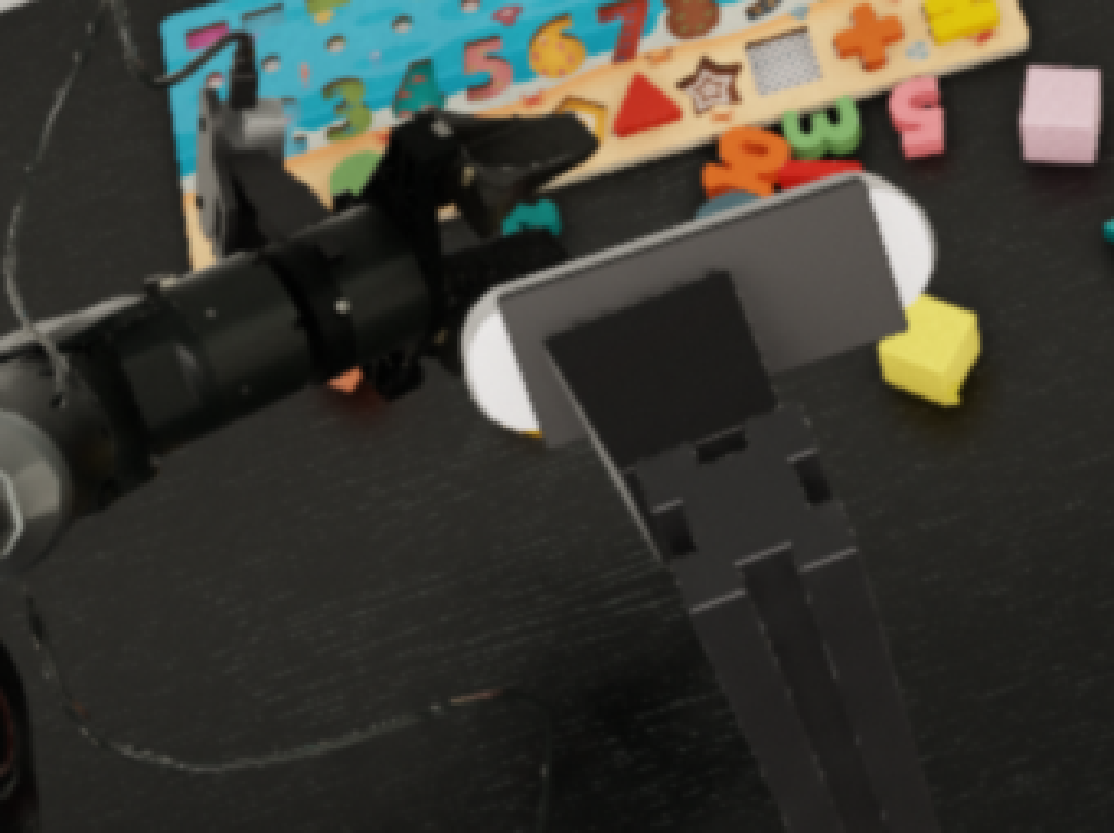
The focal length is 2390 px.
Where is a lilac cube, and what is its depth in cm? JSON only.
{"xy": [1063, 119], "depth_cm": 113.6}
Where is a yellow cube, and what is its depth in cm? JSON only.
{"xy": [952, 341], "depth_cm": 109.3}
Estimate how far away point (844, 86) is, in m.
1.206
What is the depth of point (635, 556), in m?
1.116
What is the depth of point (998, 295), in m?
1.138
